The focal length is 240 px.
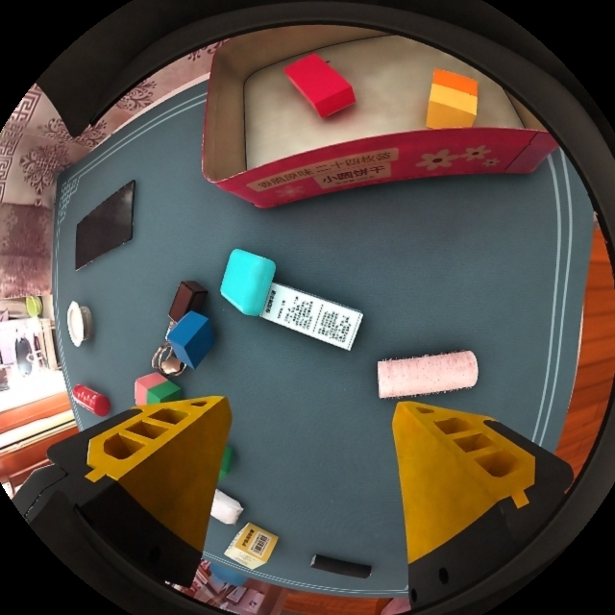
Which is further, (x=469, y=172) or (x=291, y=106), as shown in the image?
(x=291, y=106)

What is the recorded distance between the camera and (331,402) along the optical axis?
184 mm

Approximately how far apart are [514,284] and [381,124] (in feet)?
0.521

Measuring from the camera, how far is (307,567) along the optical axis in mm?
212

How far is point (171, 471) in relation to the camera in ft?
0.156

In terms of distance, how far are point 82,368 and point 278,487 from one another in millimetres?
372

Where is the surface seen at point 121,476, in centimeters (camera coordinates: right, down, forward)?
(-3.8, 3.4, 3.1)

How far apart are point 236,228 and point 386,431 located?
0.694ft

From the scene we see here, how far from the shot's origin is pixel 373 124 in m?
0.146

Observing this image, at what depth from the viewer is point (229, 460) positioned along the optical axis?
0.197m

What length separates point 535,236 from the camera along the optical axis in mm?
124

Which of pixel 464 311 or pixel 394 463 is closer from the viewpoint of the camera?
pixel 464 311

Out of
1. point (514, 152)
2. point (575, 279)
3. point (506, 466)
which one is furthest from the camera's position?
point (575, 279)

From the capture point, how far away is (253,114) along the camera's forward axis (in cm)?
17.8

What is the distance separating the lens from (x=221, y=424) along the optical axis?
0.271 ft

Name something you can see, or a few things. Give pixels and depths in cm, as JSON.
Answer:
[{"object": "blue small block", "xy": [185, 340], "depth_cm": 16.5}, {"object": "black smartphone", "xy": [116, 211], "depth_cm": 22.8}, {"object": "white carton", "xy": [316, 312], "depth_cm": 15.8}, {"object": "pink hair roller", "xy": [437, 366], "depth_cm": 14.1}, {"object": "turquoise rounded block", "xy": [246, 292], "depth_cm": 15.3}, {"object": "red long block", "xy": [338, 96], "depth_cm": 13.3}]

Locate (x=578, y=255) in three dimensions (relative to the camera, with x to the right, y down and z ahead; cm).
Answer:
(22.7, -4.4, 10.8)
